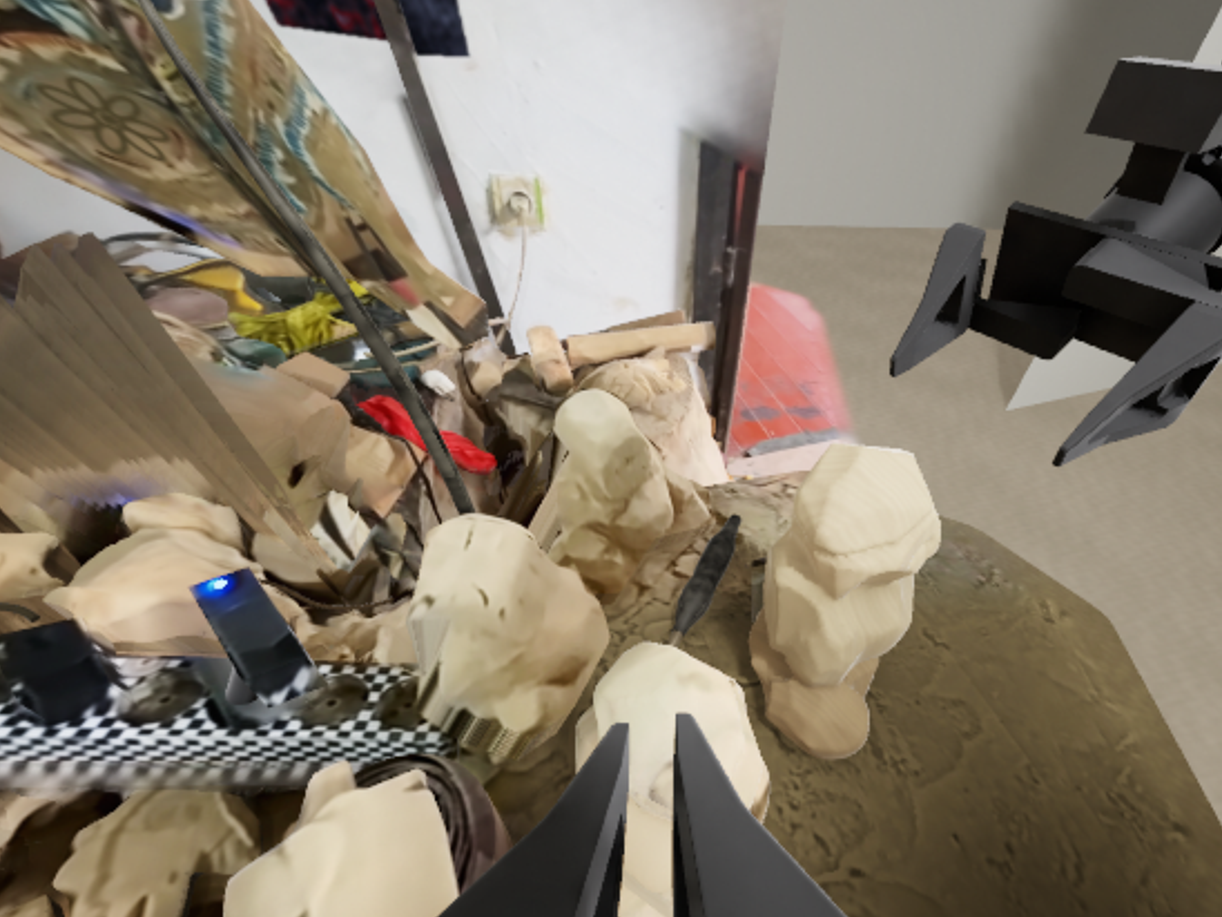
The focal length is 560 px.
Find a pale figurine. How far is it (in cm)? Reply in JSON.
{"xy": [848, 534], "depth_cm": 25.3}
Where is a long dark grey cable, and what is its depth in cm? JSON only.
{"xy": [406, 398], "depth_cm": 27.3}
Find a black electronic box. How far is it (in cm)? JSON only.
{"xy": [268, 650], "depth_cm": 28.7}
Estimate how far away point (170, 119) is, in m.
0.212
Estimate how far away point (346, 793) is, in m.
0.239
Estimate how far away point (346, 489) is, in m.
0.582
